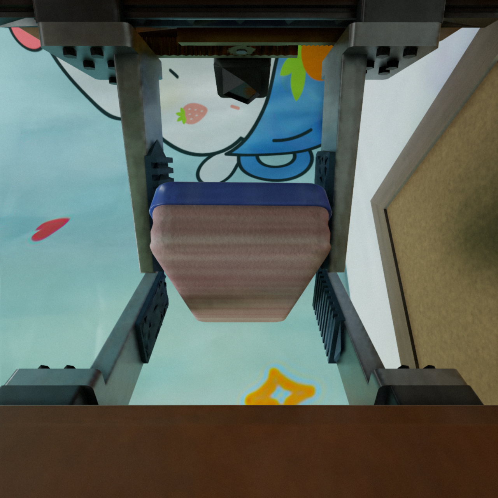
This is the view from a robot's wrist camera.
What horizontal-and-vertical displacement aligns the gripper with the spot at pixel (79, 360) (millimeters)? Write numbers in words. -> two hundred fifteen millimetres to the left and two hundred twenty-eight millimetres down
From the jaws, how far left or right is the spot at pixel (405, 76) (millimeters)? Write numbers in words. -> one hundred forty-two millimetres to the right
Aligning with the spot at pixel (482, 148). Lateral correction? Vertical correction (millimeters)? Write numbers in words. -> one hundred thirty-one millimetres to the right and sixty-two millimetres up
